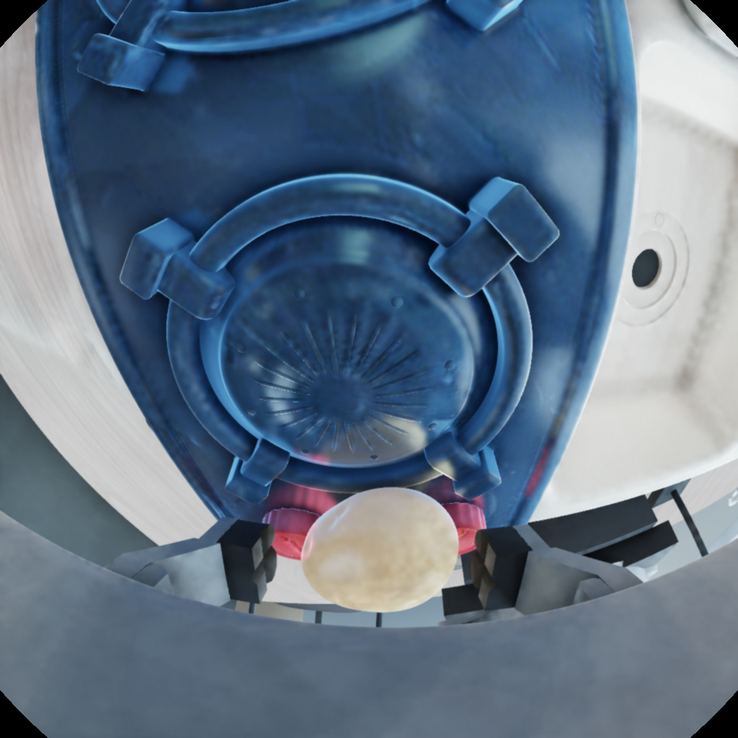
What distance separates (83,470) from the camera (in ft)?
1.005

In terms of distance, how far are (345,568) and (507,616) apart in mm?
174

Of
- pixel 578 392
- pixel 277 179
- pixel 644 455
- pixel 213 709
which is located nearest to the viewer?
pixel 213 709

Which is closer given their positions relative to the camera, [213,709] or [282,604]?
[213,709]

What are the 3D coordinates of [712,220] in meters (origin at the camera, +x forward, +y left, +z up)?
(0.088, -0.163, 0.071)

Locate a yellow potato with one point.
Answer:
(339, 551)

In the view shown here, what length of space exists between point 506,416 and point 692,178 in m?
0.146

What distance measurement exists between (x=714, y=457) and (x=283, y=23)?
0.733ft

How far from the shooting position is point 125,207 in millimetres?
46

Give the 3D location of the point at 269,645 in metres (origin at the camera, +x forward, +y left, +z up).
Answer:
(0.029, 0.012, -0.032)

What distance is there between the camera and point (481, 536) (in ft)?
0.253

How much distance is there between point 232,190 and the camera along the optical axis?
0.047 metres

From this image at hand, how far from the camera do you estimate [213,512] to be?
10.2 cm

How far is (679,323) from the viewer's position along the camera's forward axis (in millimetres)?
122

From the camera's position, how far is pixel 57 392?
0.229 metres

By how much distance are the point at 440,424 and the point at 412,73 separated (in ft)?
0.207

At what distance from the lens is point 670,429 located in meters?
0.122

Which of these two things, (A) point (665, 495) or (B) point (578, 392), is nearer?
(B) point (578, 392)
